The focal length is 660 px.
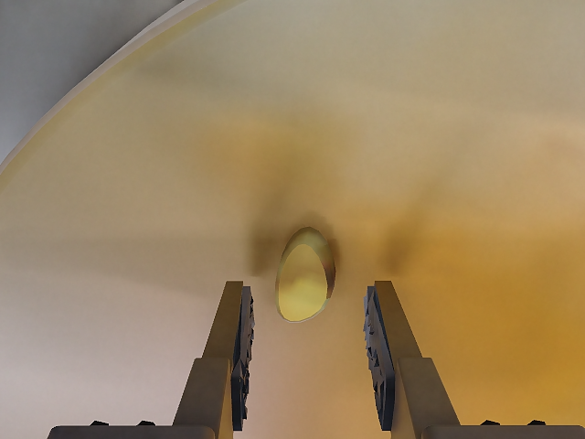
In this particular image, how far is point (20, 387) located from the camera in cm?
20.5

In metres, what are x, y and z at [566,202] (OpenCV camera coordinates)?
(0.074, -0.005, 0.180)

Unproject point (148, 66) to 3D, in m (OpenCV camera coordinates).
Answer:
(-0.036, -0.038, 0.164)

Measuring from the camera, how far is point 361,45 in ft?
0.530

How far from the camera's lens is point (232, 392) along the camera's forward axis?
14.0 cm

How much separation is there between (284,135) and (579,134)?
0.076 metres

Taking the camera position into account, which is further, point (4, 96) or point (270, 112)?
point (4, 96)

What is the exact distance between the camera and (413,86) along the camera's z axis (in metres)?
0.166

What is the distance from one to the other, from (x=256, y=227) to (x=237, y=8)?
0.058 metres

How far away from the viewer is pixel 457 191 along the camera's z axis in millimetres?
178

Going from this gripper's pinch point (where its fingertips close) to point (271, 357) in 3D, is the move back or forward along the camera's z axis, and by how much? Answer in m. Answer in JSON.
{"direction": "forward", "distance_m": 0.023}

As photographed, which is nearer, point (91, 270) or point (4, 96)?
point (91, 270)

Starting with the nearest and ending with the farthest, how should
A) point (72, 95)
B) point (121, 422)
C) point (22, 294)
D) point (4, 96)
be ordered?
point (72, 95)
point (22, 294)
point (121, 422)
point (4, 96)

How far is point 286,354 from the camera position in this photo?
7.89 inches

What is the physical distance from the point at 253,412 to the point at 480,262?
0.084 metres

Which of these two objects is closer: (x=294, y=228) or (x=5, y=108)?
(x=294, y=228)

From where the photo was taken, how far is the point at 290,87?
0.544ft

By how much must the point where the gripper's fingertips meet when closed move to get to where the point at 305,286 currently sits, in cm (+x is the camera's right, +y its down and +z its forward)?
(-0.1, -0.5, 0.5)

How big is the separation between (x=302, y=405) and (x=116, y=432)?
10.7 centimetres

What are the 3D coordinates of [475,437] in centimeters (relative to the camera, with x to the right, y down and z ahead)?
(3.0, 3.5, 10.8)

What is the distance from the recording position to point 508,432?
4.28 inches

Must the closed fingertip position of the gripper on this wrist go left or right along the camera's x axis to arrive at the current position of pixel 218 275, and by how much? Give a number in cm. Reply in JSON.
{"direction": "left", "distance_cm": 2.5}

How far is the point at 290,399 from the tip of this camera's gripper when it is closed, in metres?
0.045

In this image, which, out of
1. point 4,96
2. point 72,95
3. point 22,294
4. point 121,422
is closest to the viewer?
point 72,95

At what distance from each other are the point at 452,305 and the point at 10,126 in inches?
6.84

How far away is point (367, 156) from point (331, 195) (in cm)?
1.4

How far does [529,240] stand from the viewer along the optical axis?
184 mm
